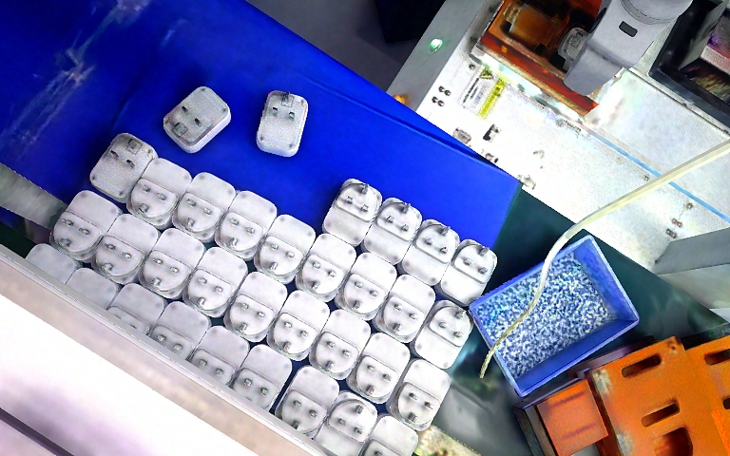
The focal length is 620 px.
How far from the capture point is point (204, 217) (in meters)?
0.763

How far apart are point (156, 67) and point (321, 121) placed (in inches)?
9.08

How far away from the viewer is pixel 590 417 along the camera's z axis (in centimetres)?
78.3

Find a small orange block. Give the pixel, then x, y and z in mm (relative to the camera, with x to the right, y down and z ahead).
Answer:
[558, 415], at (242, 234, 778)

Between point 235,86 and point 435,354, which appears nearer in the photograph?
point 435,354

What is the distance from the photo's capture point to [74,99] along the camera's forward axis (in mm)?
811

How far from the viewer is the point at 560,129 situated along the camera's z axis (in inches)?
36.70

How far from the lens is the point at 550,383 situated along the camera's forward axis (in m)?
0.836

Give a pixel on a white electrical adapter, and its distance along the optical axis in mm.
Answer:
(263, 304), 765 mm

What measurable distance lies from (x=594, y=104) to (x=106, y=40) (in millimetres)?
675

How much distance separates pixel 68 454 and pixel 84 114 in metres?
0.654

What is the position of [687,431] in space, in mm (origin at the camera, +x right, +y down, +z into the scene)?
(406, 256, 783)

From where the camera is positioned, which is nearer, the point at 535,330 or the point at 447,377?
the point at 447,377

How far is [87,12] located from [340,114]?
1.189ft

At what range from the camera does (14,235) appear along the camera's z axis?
2.572ft

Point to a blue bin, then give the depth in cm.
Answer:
(615, 294), 82.5 cm

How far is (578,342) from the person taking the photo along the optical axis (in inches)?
32.71

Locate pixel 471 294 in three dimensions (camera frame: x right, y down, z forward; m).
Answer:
(0.138, 0.086, 0.802)

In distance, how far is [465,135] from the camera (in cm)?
91.0

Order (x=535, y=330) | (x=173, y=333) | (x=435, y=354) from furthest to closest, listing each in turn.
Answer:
(x=535, y=330) → (x=435, y=354) → (x=173, y=333)

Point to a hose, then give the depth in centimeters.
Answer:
[614,205], 39.1 centimeters
